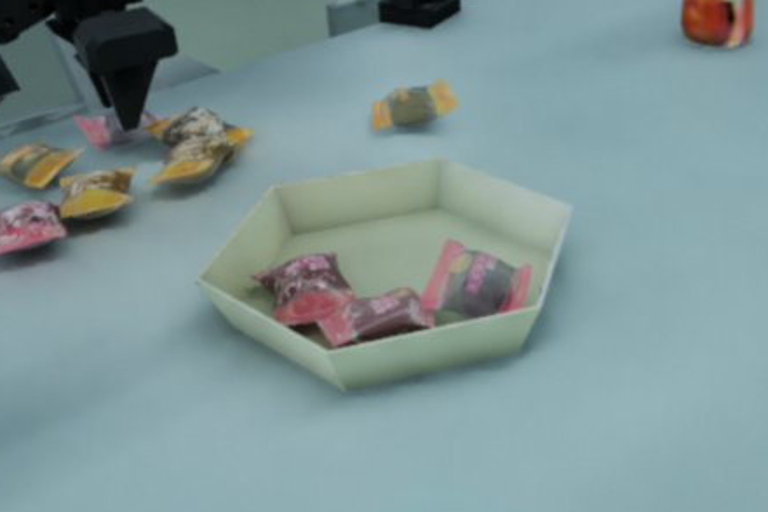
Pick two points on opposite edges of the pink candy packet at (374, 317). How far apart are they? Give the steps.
Actual size: about 5.7 cm
Opposite edges: (322, 330), (423, 305)
Size in the image = sqrt((423 - 322)^2 + (330 - 305)^2) = 104 px
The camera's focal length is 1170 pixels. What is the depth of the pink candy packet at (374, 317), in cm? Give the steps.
Depth = focal length * actual size / size in the image = 1170 * 5.7 / 104 = 64.1 cm
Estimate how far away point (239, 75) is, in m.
1.05
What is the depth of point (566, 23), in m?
1.15
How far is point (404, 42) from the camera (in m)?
1.11
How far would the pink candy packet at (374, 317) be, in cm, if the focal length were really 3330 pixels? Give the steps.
Depth = focal length * actual size / size in the image = 3330 * 5.7 / 104 = 182.5 cm
